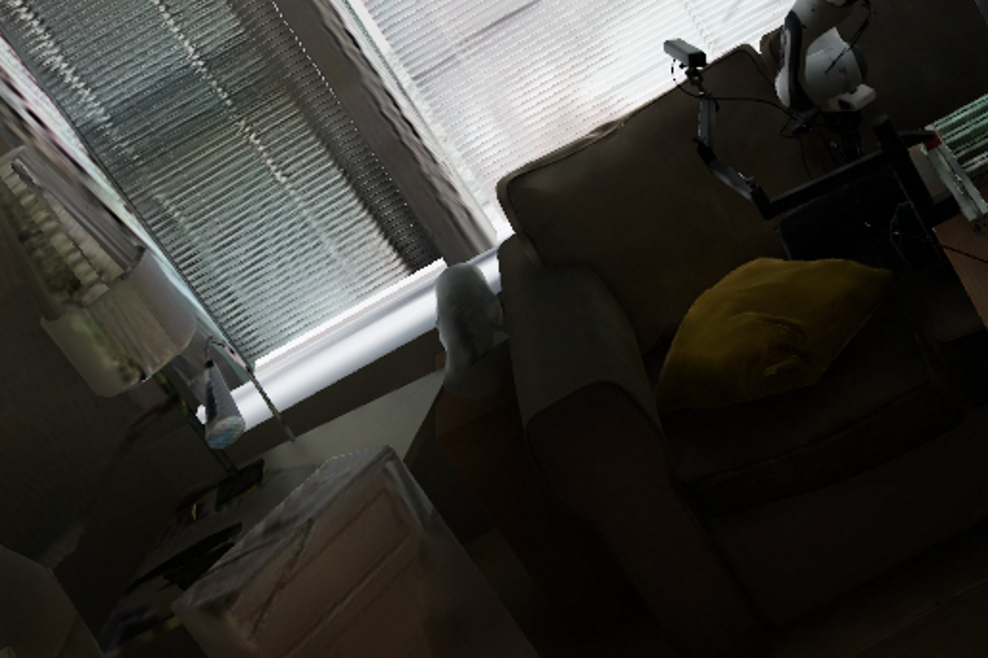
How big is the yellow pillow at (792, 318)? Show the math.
True span ≈ 44.3 cm
Edges: (667, 351), (882, 296)
Apparent span = sqrt((882 - 667)^2 + (351 - 296)^2) = 222 px
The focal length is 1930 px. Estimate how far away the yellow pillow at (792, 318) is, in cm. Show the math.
Depth = focal length * true span / apparent span = 1930 * 44.3 / 222 = 385.1 cm
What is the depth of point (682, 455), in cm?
384.1
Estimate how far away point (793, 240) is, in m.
4.04
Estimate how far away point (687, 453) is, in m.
3.84
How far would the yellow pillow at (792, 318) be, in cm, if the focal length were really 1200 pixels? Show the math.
Depth = focal length * true span / apparent span = 1200 * 44.3 / 222 = 239.5 cm
